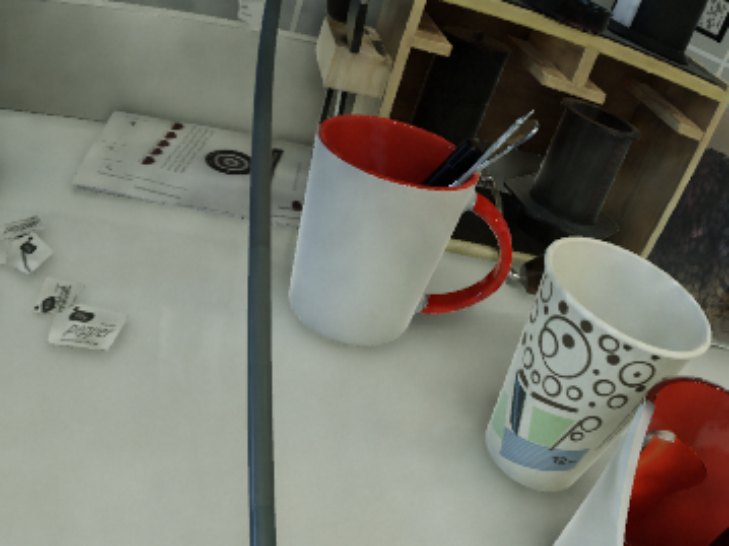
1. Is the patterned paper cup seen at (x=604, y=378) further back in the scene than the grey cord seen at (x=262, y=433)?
Yep
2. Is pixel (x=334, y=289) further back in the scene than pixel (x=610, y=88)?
Nope
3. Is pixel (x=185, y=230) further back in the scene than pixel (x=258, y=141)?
Yep
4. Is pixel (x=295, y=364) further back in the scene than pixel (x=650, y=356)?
Yep
